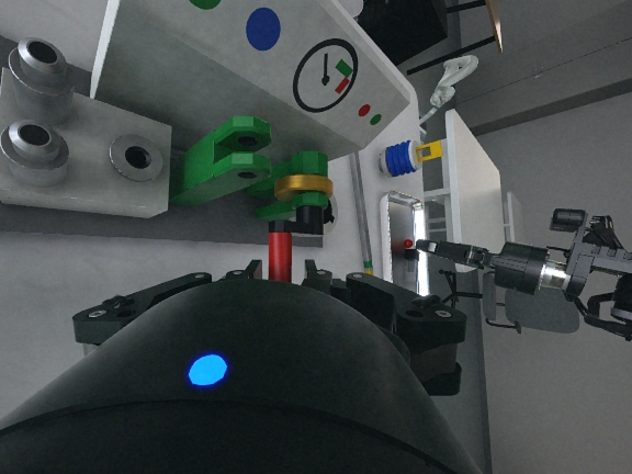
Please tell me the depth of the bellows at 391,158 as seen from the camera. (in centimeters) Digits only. 44.9
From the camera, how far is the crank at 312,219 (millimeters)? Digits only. 188
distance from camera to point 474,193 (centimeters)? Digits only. 114.5
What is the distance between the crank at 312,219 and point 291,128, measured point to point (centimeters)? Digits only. 6.6
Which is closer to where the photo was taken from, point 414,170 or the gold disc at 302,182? gold disc at 302,182
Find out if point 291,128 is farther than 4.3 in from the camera Yes
